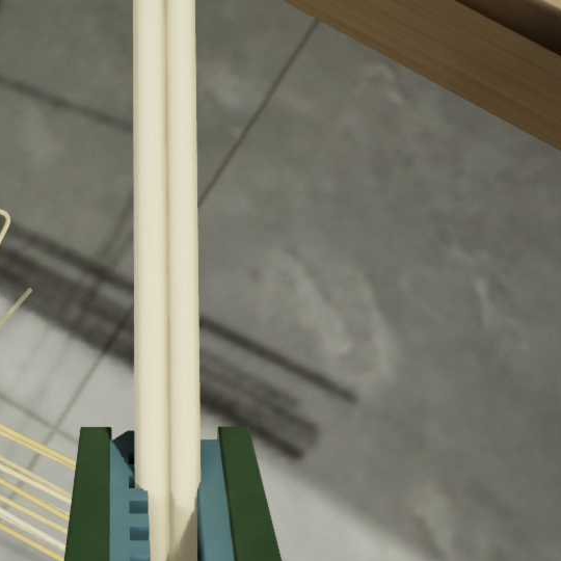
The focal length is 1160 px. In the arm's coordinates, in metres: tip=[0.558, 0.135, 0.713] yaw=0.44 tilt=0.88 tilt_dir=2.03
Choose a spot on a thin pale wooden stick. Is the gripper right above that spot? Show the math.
Thin pale wooden stick: at (149, 155)
Where the gripper would land: below the image
Error right in the image ≈ -0.001 m
Error up in the image ≈ 0.036 m
Image right, in the arm's axes = (cos(yaw), sin(yaw)) = (cos(0.44), sin(0.44)) = (0.905, 0.426)
Image up, in the arm's axes = (-sin(yaw), cos(yaw)) = (-0.426, 0.905)
Move = error right · image right + error up · image up = -0.001 · (0.905, 0.426) + 0.036 · (-0.426, 0.905) = (-0.016, 0.032) m
Target = tip + move = (0.558, 0.135) + (-0.016, 0.032) = (0.542, 0.167) m
Distance to move = √((-0.016)² + 0.032²) = 0.036 m
Lined up (within 0.02 m)? 0.036 ≥ 0.02, so no
